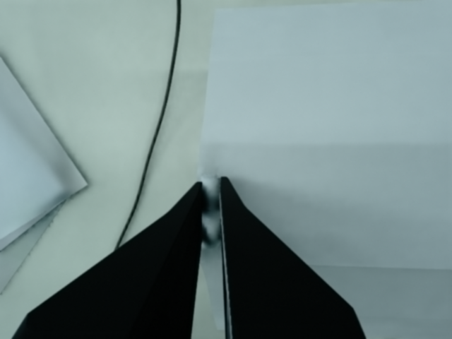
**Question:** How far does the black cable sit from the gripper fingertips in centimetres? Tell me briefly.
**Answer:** About 18.9 centimeters.

